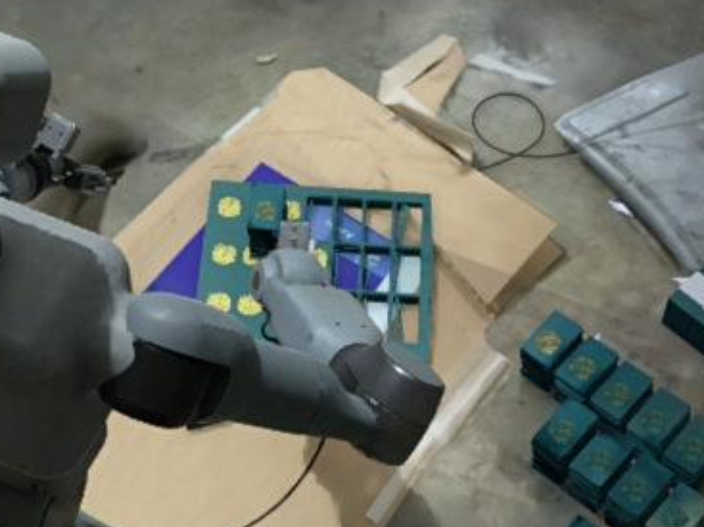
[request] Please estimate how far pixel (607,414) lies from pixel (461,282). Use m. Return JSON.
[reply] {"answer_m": 0.34}
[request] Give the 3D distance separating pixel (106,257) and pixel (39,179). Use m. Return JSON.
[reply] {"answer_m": 0.65}
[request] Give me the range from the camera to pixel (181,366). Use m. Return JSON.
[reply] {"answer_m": 1.68}
